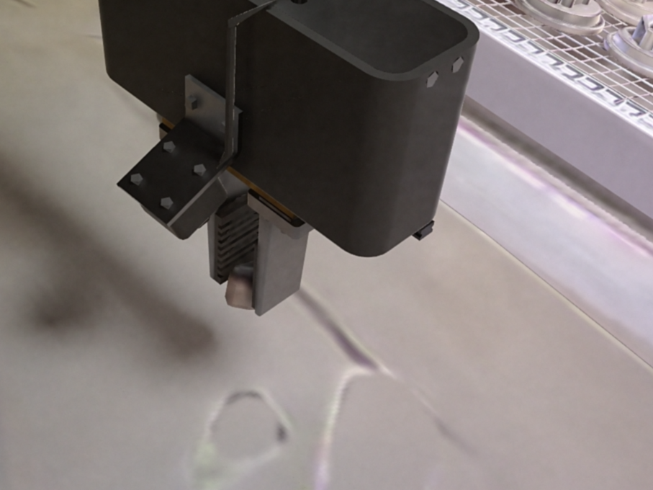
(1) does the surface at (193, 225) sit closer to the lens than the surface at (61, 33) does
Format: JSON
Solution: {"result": true}
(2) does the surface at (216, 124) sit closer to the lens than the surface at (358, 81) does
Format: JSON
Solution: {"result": false}
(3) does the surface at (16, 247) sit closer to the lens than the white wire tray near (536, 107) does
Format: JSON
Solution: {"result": true}
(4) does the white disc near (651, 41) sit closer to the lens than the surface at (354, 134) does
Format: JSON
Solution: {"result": false}
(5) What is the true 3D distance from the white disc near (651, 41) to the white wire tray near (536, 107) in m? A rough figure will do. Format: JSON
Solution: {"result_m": 0.10}
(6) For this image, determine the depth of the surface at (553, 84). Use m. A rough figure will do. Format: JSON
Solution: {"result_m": 0.66}
